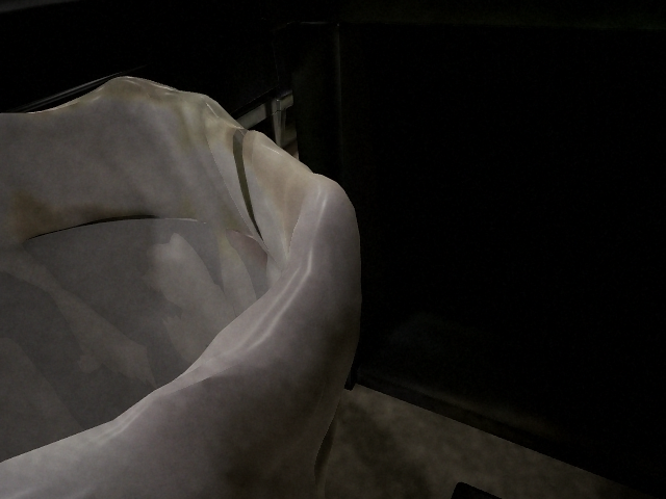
Which has more distance from the camera: point [408, 173] or point [125, 160]? Point [408, 173] is further.
I want the one farther from the camera, point [185, 164] or point [635, 314]. That would be point [635, 314].
Distance of point [346, 338] relative to point [356, 415]? ~14.9 inches
what depth is point [400, 360] at I'd estimate 18.4 inches.
Point [356, 415] is less than 36 inches from camera, true? yep
Point [346, 338] — depth? 3.8 inches from the camera.
Measure how far point [408, 173] and point [185, 164] are from each other. About 12.1 inches.
